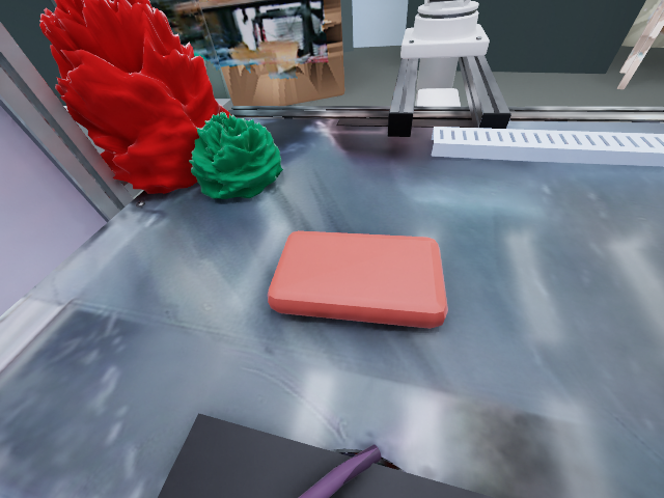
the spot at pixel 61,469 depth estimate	0.149 m
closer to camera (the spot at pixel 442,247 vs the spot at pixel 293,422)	the spot at pixel 293,422
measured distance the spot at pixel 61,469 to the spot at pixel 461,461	0.209 m
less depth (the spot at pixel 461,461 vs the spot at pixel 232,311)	the spot at pixel 461,461
